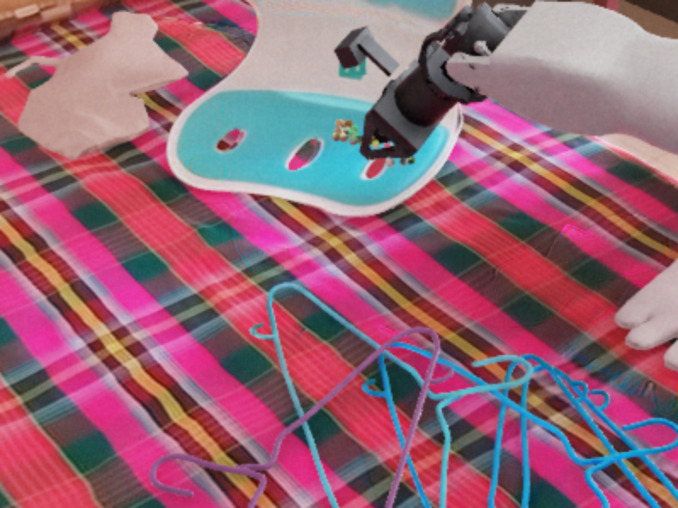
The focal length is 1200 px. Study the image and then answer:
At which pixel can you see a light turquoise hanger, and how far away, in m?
(451, 398), 1.134 m

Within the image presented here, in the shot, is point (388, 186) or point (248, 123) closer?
point (388, 186)

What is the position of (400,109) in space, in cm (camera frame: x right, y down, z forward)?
(6.5, -15.3, 127.4)

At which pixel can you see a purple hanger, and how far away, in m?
[254,468], 1.075 m

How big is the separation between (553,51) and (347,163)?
1.399 feet

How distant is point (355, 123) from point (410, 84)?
303 millimetres

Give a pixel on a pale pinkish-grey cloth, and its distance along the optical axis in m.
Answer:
[82, 109], 1.551 m

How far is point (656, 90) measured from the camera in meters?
1.049

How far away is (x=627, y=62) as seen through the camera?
3.519ft

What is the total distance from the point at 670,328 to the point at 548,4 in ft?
1.157

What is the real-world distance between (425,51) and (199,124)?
1.347 feet

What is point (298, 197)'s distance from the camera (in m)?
1.421

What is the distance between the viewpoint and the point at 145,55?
168.8cm

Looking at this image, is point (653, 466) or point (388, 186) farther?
point (388, 186)

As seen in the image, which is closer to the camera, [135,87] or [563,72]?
[563,72]

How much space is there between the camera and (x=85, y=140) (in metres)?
1.514

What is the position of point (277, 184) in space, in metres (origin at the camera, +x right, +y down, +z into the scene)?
(-0.074, -0.084, 1.444)

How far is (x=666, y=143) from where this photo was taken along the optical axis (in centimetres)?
106.7

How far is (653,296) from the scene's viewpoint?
1.269 meters

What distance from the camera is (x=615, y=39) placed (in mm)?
1092
